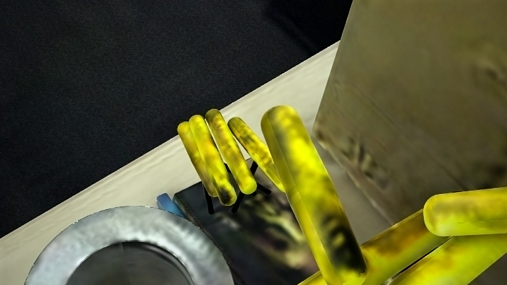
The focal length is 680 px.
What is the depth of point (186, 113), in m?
1.590
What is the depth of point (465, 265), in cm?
29.0
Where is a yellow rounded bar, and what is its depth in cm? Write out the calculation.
Location: (458, 215)
Endpoints: (464, 191), (466, 234)
Apparent size = sqrt((466 - 464)**2 + (234 - 191)**2) = 43 px
Real size ~ 1.8 cm
Depth = focal length * real size / apparent size = 680 * 1.8 / 43 = 28.5 cm
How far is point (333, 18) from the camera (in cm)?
177.3
